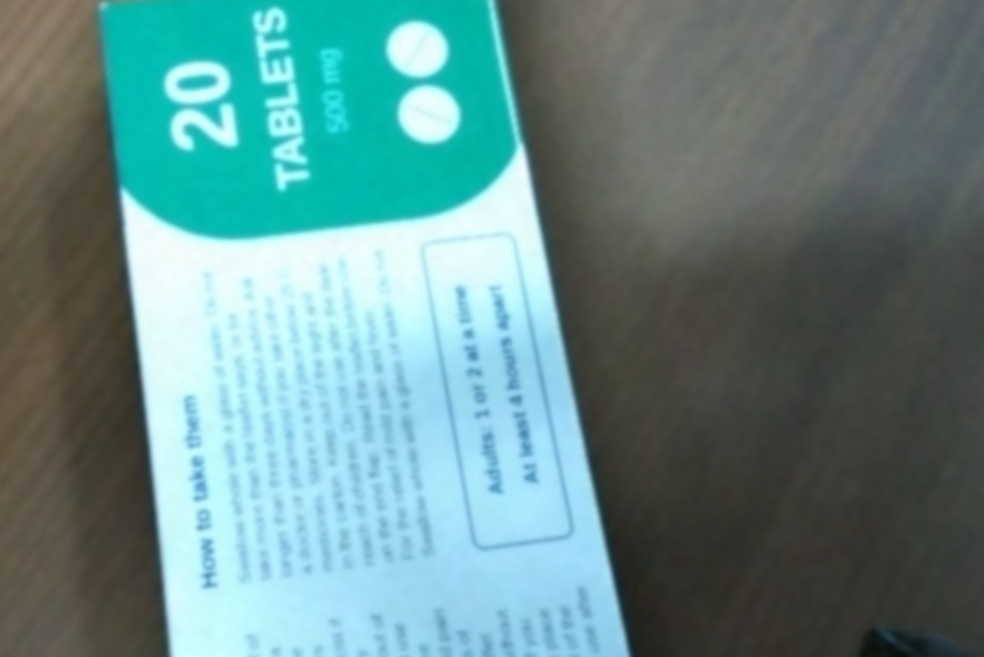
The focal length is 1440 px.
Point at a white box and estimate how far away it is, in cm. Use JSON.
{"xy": [344, 284], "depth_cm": 17.1}
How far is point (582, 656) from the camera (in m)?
0.16
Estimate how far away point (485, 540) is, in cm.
16.1
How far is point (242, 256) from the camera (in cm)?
17.2
